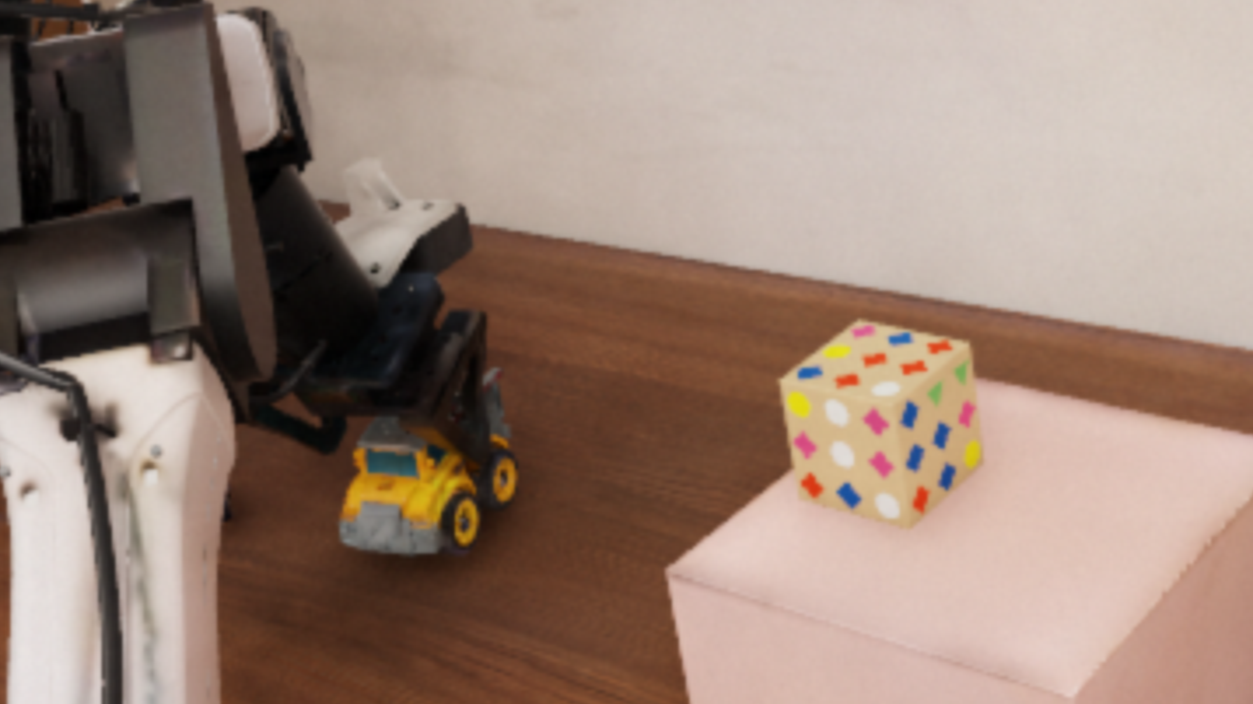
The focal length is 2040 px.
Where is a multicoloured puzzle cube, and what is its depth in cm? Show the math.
Pixel: (855, 443)
Edges: (870, 322), (895, 525)
Apparent size = √((895 − 870)² + (525 − 322)²) = 205 px
Physical size ≈ 8.5 cm
Depth = focal length × physical size ÷ apparent size = 2040 × 8.5 ÷ 205 = 84.6 cm
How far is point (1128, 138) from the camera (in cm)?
110.6
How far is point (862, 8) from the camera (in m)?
1.179
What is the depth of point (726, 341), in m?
1.210
